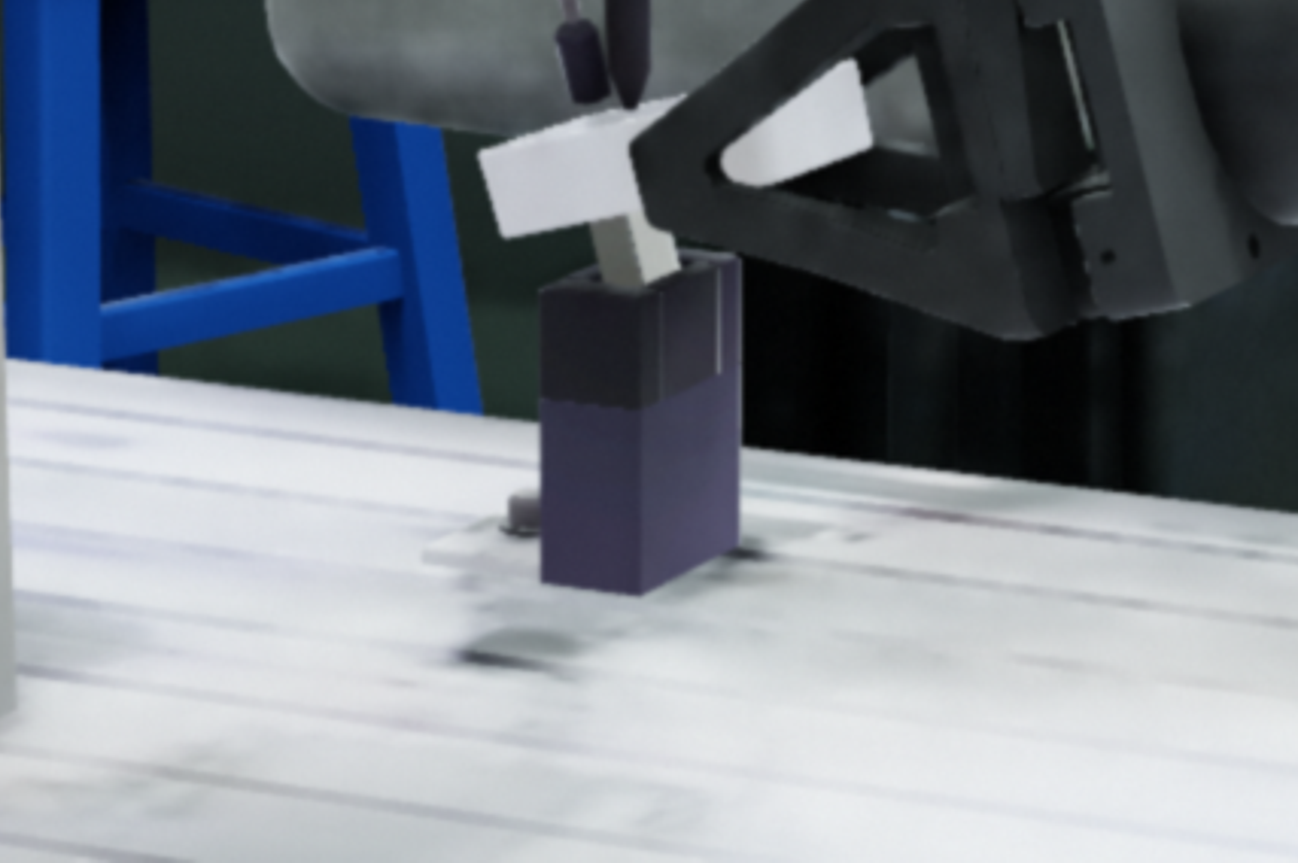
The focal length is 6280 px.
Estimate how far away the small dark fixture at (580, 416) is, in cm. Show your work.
Real size ≈ 5.1 cm
Edge pixels: (580, 271), (580, 588)
Size in pixels = 588 − 271 = 317 px
Depth = focal length × real size / size in pixels = 6280 × 5.1 / 317 = 101.0 cm
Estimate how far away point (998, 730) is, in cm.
94.5
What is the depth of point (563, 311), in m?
1.007
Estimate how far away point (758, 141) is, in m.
0.987
